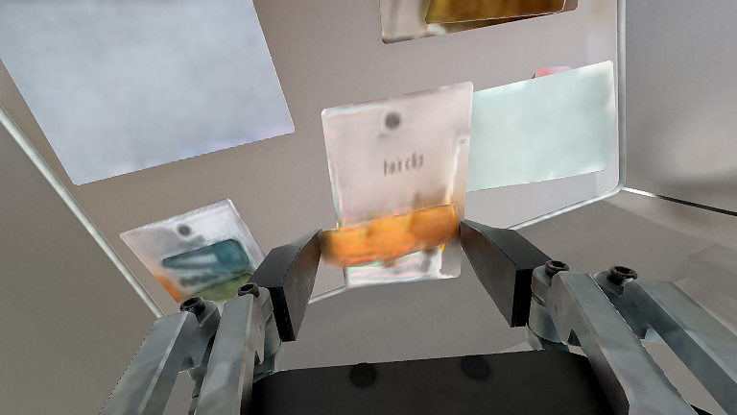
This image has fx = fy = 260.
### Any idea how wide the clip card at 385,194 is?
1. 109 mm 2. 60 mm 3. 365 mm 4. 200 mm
2

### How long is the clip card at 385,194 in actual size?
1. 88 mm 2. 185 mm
1

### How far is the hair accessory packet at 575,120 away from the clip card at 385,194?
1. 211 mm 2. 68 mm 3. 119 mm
3

